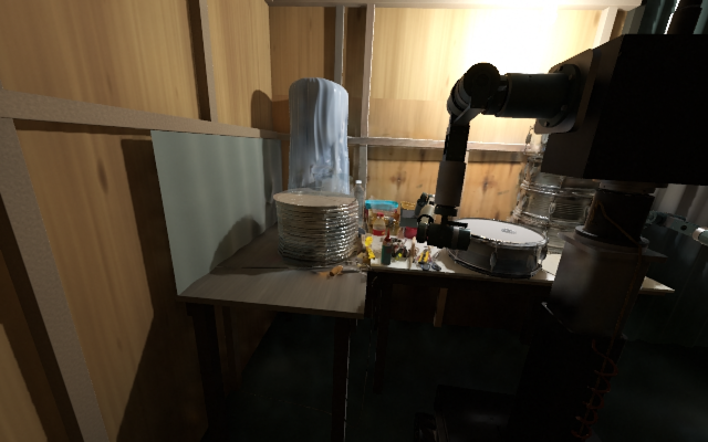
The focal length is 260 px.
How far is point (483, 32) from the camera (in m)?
1.396
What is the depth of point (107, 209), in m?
0.648
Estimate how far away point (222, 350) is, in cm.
122.4
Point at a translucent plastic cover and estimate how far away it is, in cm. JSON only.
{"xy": [316, 111], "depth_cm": 129.2}
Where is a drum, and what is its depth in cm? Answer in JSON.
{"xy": [495, 248], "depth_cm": 100.2}
